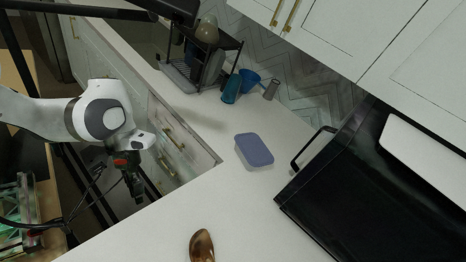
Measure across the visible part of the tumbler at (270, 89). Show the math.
Actual size ≈ 12.3 cm
Edge pixels: (266, 99), (276, 79)
Size in the image = √((276 - 266)² + (99 - 79)²) = 22 px
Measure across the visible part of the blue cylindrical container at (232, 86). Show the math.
Actual size ≈ 15.2 cm
Edge pixels: (226, 103), (237, 74)
Size in the image = √((237 - 226)² + (103 - 74)²) = 31 px
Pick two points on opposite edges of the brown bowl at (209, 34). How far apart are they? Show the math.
Actual size ≈ 10.1 cm
Edge pixels: (196, 29), (218, 36)
Size in the image = √((218 - 196)² + (36 - 29)²) = 23 px
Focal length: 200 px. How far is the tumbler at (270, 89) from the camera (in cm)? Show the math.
Distance = focal length × actual size / size in the image = 200 × 12.3 / 22 = 111.8 cm
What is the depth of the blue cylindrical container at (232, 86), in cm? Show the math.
Distance = focal length × actual size / size in the image = 200 × 15.2 / 31 = 98.1 cm
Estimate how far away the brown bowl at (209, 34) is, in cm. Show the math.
Distance = focal length × actual size / size in the image = 200 × 10.1 / 23 = 87.8 cm
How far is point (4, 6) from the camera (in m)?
0.437
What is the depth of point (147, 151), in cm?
134.1
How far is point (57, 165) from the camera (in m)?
1.519
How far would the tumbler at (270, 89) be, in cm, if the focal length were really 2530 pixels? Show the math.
Distance = focal length × actual size / size in the image = 2530 × 12.3 / 22 = 1414.5 cm
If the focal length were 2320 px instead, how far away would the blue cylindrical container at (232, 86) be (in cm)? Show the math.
Distance = focal length × actual size / size in the image = 2320 × 15.2 / 31 = 1137.5 cm
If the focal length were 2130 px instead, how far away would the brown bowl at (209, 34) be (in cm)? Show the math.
Distance = focal length × actual size / size in the image = 2130 × 10.1 / 23 = 935.3 cm
